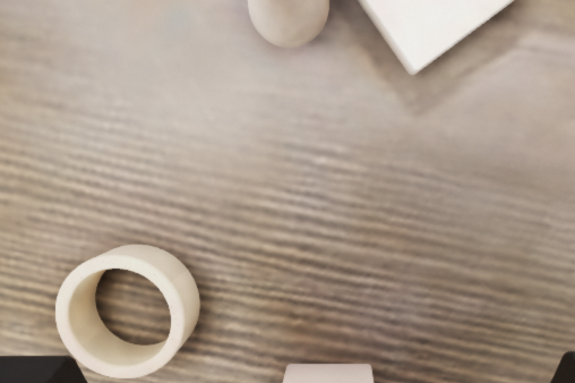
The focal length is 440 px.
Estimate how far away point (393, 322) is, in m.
0.15
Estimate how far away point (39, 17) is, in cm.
13.5
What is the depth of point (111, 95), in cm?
13.9
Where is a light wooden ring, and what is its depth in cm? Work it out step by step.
Location: (143, 260)
Endpoints: (82, 264), (173, 355)
Span in pixels = sqrt((173 - 82)^2 + (355 - 264)^2) = 129 px
True span ≈ 3.9 cm
Depth = focal length * true span / span in pixels = 440 * 3.9 / 129 = 13.3 cm
